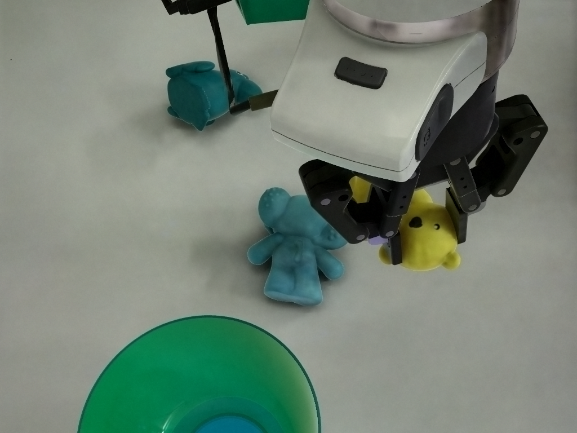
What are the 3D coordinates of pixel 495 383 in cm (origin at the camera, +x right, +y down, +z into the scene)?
(14.1, 11.4, 54.4)

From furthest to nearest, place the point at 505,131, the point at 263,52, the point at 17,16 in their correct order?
the point at 17,16
the point at 263,52
the point at 505,131

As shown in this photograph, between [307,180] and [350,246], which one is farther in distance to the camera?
[350,246]

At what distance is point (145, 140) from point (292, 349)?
0.24 m

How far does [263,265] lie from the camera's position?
617mm

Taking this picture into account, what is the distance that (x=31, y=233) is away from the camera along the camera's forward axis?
0.67 m

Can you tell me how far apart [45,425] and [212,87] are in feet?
0.96

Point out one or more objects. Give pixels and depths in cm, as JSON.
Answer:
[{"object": "teal toy", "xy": [198, 91], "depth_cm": 64.4}, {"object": "light blue toy", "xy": [290, 271], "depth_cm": 58.5}]

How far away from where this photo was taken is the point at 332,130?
31.7 centimetres

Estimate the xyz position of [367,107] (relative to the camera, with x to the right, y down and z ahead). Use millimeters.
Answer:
(31, -43, 315)

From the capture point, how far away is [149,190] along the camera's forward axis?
0.67 m

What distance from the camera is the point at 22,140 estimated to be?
2.359ft

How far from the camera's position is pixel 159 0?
2.553ft

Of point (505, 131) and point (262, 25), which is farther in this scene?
point (262, 25)

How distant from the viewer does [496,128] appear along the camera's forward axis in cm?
42.6

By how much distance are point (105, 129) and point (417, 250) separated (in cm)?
33.7

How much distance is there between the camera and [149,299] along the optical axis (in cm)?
61.9

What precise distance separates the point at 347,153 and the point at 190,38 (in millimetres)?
468
